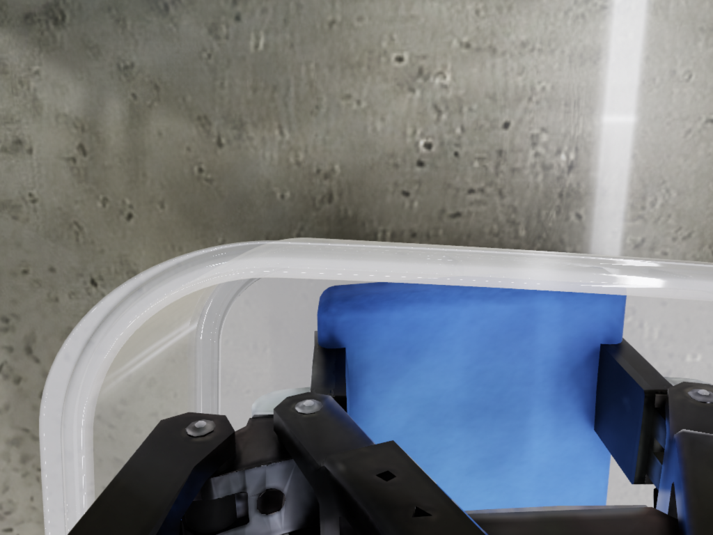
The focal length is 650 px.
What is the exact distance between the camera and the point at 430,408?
0.496ft

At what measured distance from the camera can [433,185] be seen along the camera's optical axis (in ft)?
0.564

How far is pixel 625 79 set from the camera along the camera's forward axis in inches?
6.49

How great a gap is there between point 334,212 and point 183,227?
4.1 centimetres

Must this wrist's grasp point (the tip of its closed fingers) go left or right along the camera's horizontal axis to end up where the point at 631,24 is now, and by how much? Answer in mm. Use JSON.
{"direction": "right", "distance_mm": 43}

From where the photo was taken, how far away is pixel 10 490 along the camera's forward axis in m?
0.196

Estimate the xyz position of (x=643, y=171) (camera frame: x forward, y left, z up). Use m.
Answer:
(0.170, -0.075, 0.025)

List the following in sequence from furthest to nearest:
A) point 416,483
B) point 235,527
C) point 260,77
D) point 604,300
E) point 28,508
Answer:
point 28,508, point 260,77, point 604,300, point 235,527, point 416,483

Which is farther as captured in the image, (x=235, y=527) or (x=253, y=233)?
(x=253, y=233)

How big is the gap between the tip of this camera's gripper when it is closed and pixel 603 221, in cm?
5.3

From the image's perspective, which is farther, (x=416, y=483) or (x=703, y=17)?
(x=703, y=17)

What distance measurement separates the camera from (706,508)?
0.271 feet

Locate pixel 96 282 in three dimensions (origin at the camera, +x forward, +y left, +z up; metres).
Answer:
(0.179, 0.071, -0.004)

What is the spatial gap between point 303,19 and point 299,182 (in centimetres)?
4.0

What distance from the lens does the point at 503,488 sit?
0.513ft

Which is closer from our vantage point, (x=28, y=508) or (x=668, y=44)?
(x=668, y=44)

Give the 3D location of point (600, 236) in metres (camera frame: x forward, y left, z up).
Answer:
(0.175, -0.065, 0.008)

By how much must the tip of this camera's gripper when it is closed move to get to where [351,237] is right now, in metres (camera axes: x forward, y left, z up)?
(0.007, 0.027, 0.030)

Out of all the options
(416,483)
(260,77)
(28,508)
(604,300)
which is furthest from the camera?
(28,508)

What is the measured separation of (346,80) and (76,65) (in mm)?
68

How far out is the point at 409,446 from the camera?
15.3 cm

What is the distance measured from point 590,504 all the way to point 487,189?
82mm

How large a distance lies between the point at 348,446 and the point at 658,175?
11.7 centimetres

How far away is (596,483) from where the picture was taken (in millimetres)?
156

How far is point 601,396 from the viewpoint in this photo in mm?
147

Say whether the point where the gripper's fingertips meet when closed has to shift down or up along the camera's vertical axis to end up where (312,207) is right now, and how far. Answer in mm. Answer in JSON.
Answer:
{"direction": "up", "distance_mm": 38}

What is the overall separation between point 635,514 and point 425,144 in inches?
4.08
